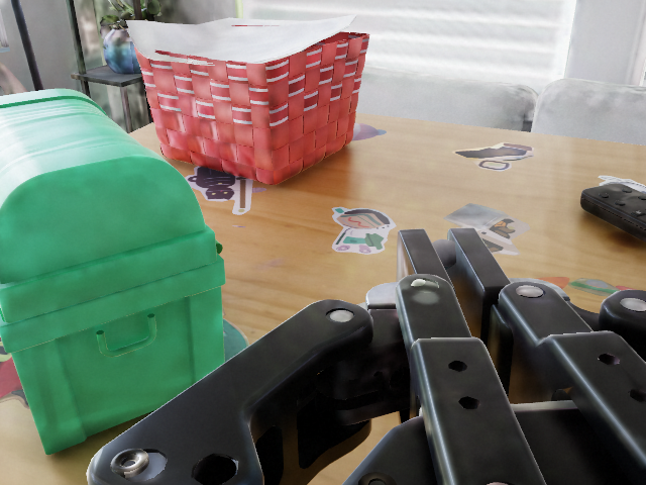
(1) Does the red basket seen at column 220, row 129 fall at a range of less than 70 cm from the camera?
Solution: yes
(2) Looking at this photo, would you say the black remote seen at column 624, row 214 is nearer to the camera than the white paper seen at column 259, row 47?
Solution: yes
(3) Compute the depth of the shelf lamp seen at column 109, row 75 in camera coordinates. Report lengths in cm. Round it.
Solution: 195 cm
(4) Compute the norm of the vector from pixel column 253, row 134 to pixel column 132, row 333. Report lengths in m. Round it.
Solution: 0.23 m
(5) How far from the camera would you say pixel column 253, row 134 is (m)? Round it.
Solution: 0.43 m
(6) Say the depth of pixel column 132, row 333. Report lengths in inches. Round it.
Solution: 9 in
